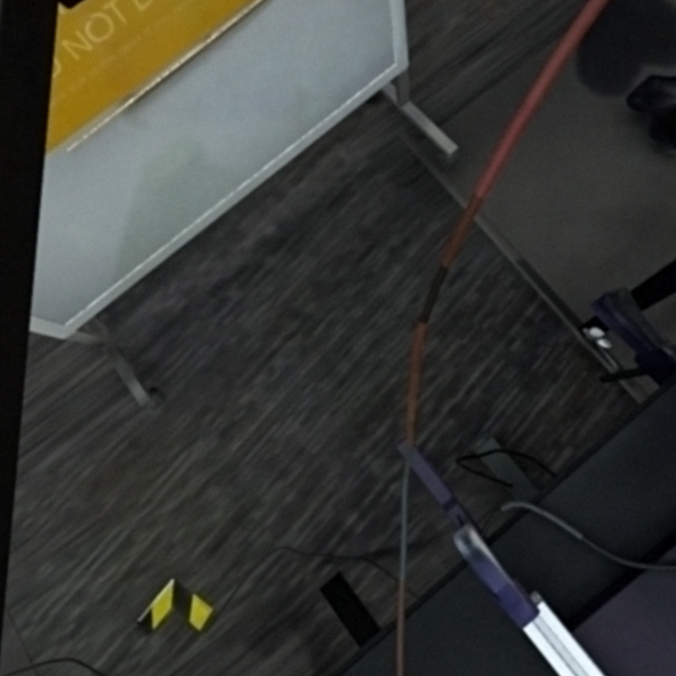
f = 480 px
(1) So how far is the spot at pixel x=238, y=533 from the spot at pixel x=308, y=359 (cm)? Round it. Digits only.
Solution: 54
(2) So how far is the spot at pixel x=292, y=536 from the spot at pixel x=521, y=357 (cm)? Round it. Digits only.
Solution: 84
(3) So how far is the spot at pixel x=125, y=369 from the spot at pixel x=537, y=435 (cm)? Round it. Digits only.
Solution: 122
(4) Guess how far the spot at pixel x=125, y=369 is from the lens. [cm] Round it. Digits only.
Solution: 151
